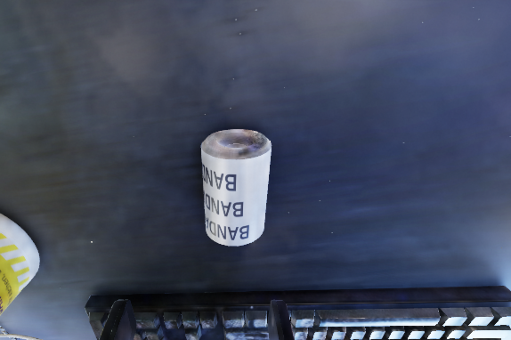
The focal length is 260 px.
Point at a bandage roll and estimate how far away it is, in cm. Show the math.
Position in the image: (237, 197)
Endpoints: (236, 129), (236, 245)
Apparent span = 245 − 129 = 116 px
Actual span ≈ 8.3 cm
Depth = focal length × actual span / apparent span = 260 × 8.3 / 116 = 18.6 cm
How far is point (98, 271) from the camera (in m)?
0.28
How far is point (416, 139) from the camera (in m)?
0.19
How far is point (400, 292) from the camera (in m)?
0.27
